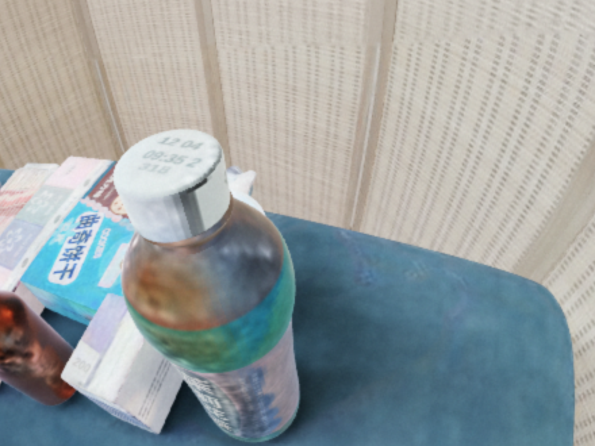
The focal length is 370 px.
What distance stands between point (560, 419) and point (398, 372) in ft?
0.510

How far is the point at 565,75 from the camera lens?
1.273 ft

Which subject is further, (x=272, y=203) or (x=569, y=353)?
(x=272, y=203)

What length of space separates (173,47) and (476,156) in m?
0.871

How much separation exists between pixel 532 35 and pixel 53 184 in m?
0.647

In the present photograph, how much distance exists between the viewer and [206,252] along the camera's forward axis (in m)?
0.098

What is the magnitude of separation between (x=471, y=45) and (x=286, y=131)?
22.69 inches

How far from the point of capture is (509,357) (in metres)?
0.258

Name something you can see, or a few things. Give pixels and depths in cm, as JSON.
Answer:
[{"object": "drink bottle", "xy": [219, 343], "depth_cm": 10.3}, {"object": "dark bottle", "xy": [37, 350], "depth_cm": 18.4}]

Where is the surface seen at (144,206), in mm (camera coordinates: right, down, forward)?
(-36, -5, 82)

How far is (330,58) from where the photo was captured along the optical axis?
0.777m

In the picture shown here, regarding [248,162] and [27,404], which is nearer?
[27,404]

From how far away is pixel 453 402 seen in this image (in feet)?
0.769

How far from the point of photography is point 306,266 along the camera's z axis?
318 mm

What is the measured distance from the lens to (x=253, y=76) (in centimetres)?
92.4

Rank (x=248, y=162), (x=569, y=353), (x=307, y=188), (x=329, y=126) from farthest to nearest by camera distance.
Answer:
(x=248, y=162) > (x=307, y=188) > (x=329, y=126) > (x=569, y=353)

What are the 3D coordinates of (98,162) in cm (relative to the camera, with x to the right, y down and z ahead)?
(-21.5, -7.2, 35.7)

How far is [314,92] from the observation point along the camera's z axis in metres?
0.861
